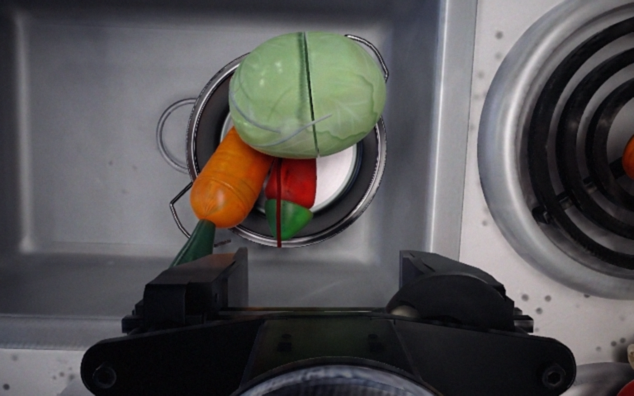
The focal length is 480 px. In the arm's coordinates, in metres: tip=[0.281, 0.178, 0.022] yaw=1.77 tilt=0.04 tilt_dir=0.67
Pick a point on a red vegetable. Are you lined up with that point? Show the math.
Red vegetable: at (295, 179)
Where the gripper would land: (318, 236)
Gap right in the picture ≈ -0.011 m
Gap up in the picture ≈ 0.030 m
Picture right, in the arm's axes = (cos(yaw), sin(yaw)) = (cos(1.77), sin(1.77)) = (-0.198, 0.980)
Picture up, in the arm's axes = (-sin(yaw), cos(yaw)) = (-0.980, -0.198)
Move = gap right × picture right + gap up × picture up = -0.011 × (-0.198, 0.980) + 0.030 × (-0.980, -0.198) = (-0.027, -0.017) m
Target = tip + move = (0.281, 0.178) + (-0.027, -0.017) = (0.254, 0.161) m
Length of the move = √((-0.027)² + (-0.017)²) = 0.032 m
Lined up (within 0.02 m)? 0.032 ≥ 0.02, so no
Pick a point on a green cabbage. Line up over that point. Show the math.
Green cabbage: at (309, 81)
Where the gripper would land: (318, 236)
Gap right in the picture ≈ -0.004 m
Gap up in the picture ≈ 0.074 m
Picture right, in the arm's axes = (cos(yaw), sin(yaw)) = (cos(1.77), sin(1.77)) = (-0.198, 0.980)
Picture up, in the arm's axes = (-sin(yaw), cos(yaw)) = (-0.980, -0.198)
Move = gap right × picture right + gap up × picture up = -0.004 × (-0.198, 0.980) + 0.074 × (-0.980, -0.198) = (-0.072, -0.019) m
Target = tip + move = (0.281, 0.178) + (-0.072, -0.019) = (0.209, 0.159) m
Length of the move = √((-0.072)² + (-0.019)²) = 0.074 m
Lined up to begin with (within 0.02 m)? 0.074 ≥ 0.02, so no
